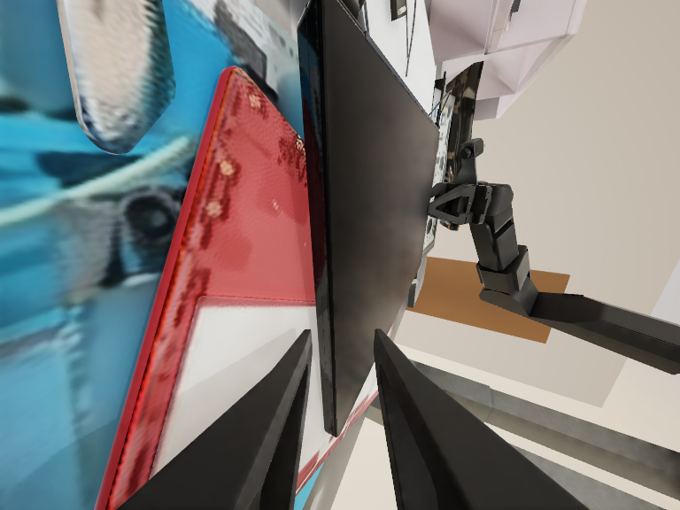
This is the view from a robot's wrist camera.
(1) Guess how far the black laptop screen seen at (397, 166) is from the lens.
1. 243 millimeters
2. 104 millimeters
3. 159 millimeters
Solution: 3
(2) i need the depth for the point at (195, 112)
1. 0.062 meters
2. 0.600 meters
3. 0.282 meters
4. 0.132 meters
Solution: 1
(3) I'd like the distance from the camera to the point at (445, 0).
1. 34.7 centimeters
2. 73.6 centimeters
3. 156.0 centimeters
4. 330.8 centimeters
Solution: 1
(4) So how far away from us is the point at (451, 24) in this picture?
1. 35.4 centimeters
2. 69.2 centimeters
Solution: 1
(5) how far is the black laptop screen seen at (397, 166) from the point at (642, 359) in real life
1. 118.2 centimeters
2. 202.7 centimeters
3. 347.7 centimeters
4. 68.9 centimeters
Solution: 4
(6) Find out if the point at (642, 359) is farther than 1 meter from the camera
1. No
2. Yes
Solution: 1
